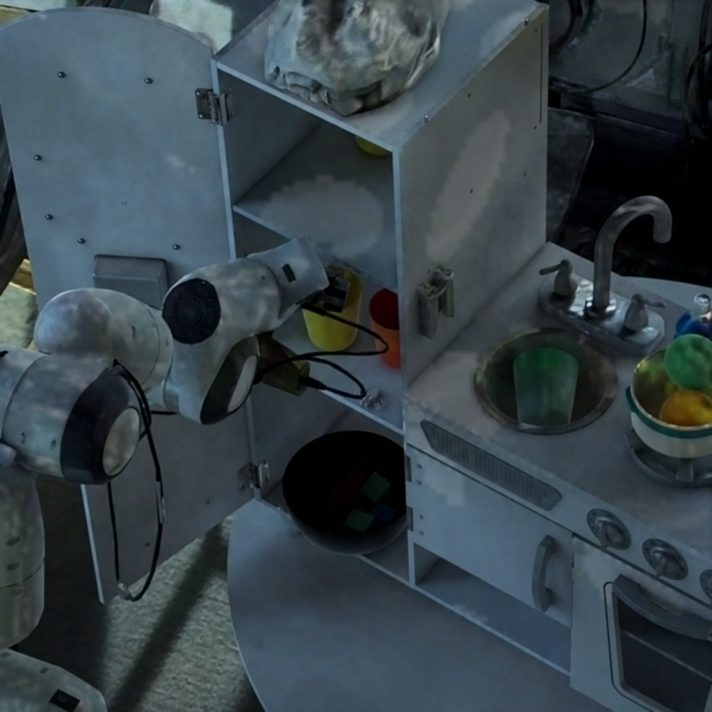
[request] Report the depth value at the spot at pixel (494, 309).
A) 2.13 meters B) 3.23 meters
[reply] B) 3.23 meters
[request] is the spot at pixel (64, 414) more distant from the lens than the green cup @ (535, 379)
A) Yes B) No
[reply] B) No
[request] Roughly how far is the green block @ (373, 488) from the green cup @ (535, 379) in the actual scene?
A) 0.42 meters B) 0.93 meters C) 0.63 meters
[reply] A) 0.42 meters
